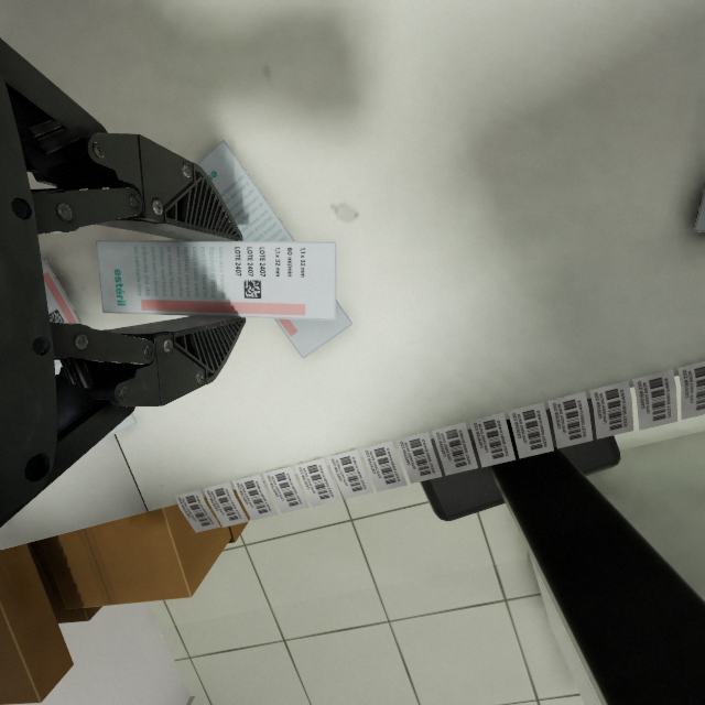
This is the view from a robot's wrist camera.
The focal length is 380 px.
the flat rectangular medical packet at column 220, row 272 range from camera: 18.6cm
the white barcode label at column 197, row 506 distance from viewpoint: 26.0cm
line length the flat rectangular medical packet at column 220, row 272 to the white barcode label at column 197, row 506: 16.8cm
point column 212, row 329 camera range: 16.1cm
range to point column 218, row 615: 163.3cm
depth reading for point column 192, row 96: 21.4cm
